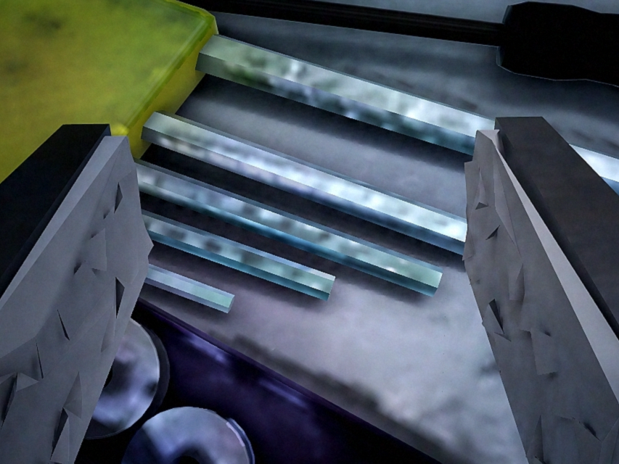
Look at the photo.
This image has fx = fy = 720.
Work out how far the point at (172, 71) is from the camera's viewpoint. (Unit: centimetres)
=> I'd estimate 11.7 centimetres.
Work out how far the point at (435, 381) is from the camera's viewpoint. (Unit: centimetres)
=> I'd estimate 11.8 centimetres.
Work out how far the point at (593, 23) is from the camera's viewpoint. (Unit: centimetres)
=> I'd estimate 11.6 centimetres.
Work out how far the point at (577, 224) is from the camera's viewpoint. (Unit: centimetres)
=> I'd estimate 4.9 centimetres.
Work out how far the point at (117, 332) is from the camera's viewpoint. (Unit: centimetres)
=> I'd estimate 6.3 centimetres.
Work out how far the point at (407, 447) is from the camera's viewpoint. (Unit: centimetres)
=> I'd estimate 12.3 centimetres.
